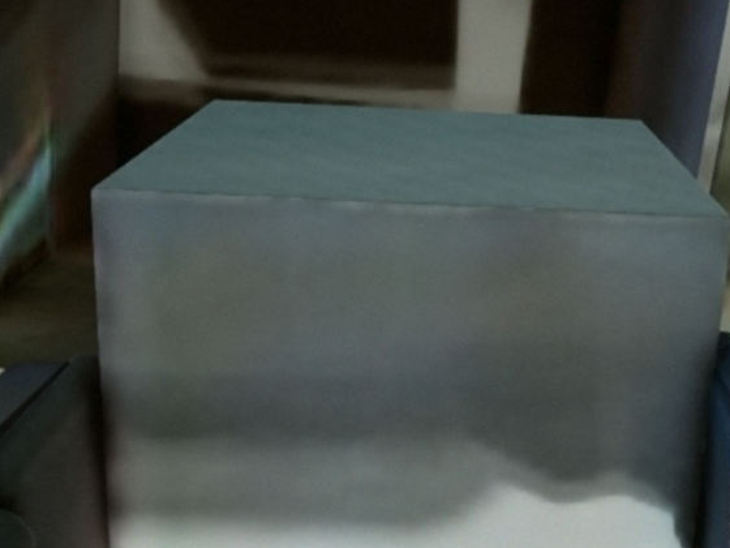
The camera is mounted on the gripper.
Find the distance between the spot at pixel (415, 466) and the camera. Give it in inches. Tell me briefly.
The spot at pixel (415, 466) sits about 4.6 inches away.

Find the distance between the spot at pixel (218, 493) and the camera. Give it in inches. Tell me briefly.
The spot at pixel (218, 493) sits about 4.7 inches away.

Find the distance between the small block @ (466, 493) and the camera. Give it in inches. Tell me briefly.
The small block @ (466, 493) sits about 4.7 inches away.

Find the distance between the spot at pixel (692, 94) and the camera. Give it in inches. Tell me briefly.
The spot at pixel (692, 94) sits about 8.0 inches away.

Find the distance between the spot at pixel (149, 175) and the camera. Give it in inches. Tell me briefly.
The spot at pixel (149, 175) sits about 4.7 inches away.

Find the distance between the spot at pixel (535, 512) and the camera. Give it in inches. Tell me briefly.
The spot at pixel (535, 512) sits about 4.7 inches away.

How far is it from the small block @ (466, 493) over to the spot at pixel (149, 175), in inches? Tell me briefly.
Roughly 1.7 inches in a straight line.

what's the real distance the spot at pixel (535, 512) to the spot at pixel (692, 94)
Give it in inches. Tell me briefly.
Around 4.2 inches.

